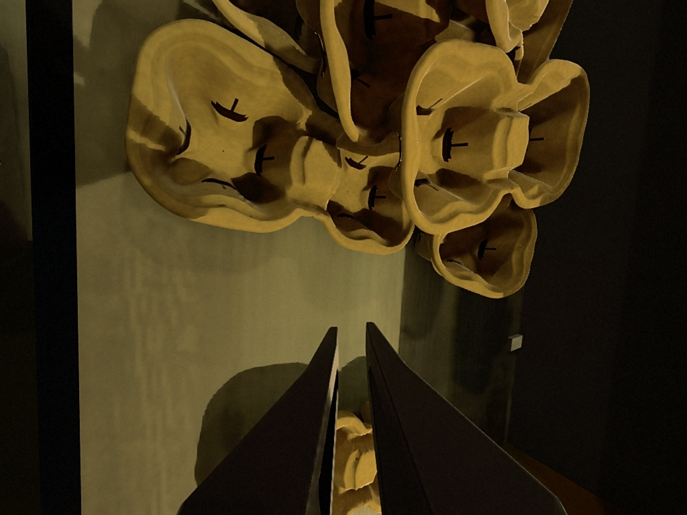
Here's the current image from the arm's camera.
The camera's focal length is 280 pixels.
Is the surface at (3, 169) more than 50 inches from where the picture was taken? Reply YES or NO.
NO
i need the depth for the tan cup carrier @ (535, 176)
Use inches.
11.0 inches
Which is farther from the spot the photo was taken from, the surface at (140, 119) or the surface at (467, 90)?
The surface at (467, 90)
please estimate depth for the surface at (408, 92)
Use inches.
5.7 inches
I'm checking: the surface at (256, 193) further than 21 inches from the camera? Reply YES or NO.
NO
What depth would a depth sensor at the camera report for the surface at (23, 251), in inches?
24.9 inches
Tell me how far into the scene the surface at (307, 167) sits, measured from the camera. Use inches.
7.7 inches
